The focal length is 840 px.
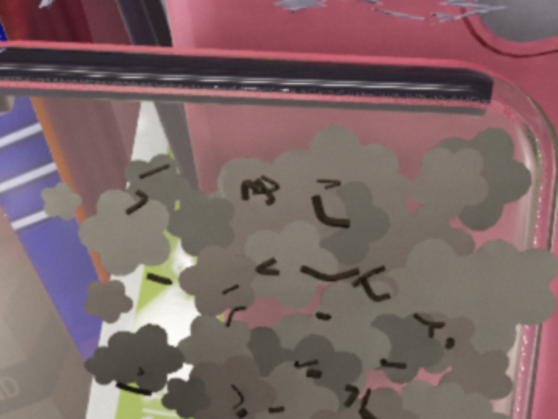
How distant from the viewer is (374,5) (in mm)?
106

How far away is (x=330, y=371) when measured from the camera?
9.2cm

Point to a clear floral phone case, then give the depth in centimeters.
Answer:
(152, 260), 8.6 centimeters

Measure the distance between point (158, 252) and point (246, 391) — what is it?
1.9cm

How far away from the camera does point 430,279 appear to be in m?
0.088

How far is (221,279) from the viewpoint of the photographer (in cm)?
8.7

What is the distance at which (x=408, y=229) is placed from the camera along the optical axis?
86 millimetres

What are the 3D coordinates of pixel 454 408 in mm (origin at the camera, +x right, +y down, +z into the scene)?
(19, 22, 94)

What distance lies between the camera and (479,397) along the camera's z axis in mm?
94

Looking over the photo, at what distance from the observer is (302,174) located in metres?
0.083

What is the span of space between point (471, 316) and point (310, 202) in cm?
2.2

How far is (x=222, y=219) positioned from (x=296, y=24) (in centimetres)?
3.3

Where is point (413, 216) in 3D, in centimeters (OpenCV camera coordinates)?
(1.4, 0.1, 8.6)

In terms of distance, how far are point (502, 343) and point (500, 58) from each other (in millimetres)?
39

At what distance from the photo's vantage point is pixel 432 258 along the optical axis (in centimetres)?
8.7
